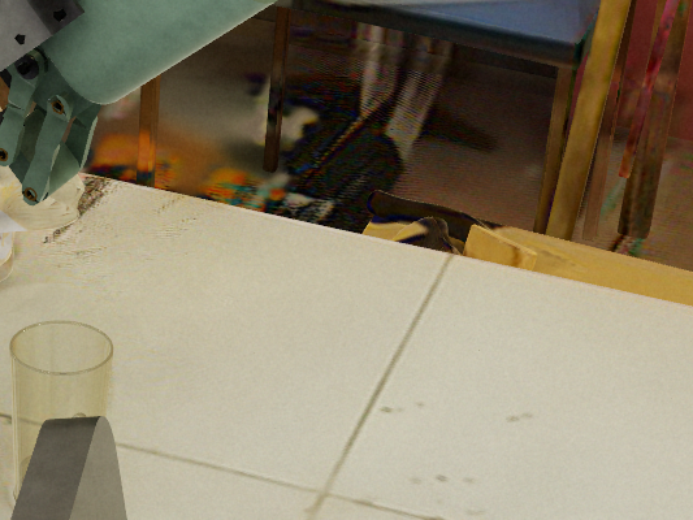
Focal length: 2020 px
Operator: Find the distance between pixel (516, 466) and the camera.
Robot: Pixel (516, 466) is at a depth of 4.9 feet.
Operator: Does pixel (496, 489) appear deeper in the image than pixel (82, 221)? (yes/no)
Robot: no
Operator: Any idea how far pixel (189, 385) is from pixel (496, 489)?
Robot: distance from pixel (189, 385) to pixel (496, 489) is roughly 0.8 feet
